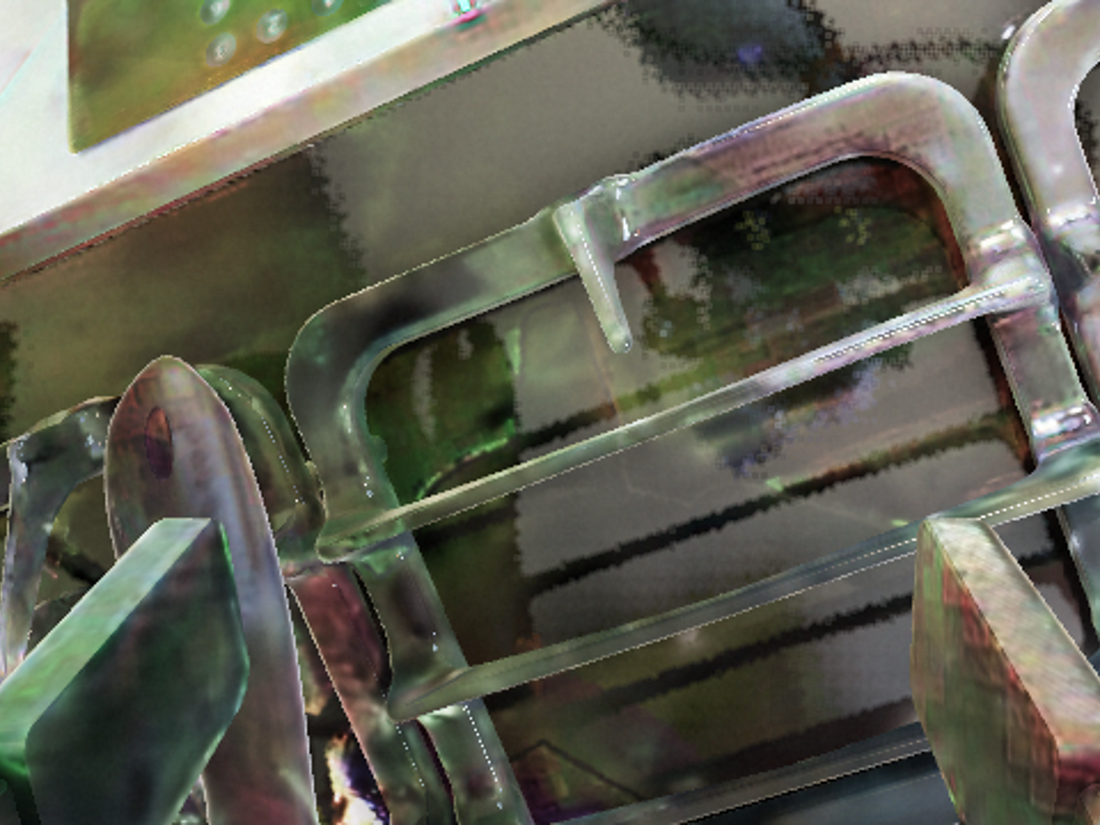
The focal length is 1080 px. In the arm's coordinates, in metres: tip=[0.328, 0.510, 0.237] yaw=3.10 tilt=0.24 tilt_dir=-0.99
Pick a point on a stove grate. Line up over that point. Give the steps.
Stove grate: pixel (977, 186)
Spot straight below the gripper: (712, 353)
Offset right in the picture ≈ 0.070 m
Offset up in the picture ≈ 0.048 m
Picture right, in the arm's axes = (cos(yaw), sin(yaw)) = (cos(3.10), sin(3.10)) = (-0.999, 0.042)
Picture up, in the arm's axes = (-sin(yaw), cos(yaw)) = (-0.042, -0.999)
Move = offset right × picture right + offset up × picture up = 0.070 × (-0.999, 0.042) + 0.048 × (-0.042, -0.999) = (-0.072, -0.045) m
Target = tip + move = (0.328, 0.510) + (-0.072, -0.045) = (0.256, 0.465) m
Distance to move = √((-0.072)² + (-0.045)²) = 0.085 m
Lined up to begin with (within 0.02 m)? 0.085 ≥ 0.02, so no
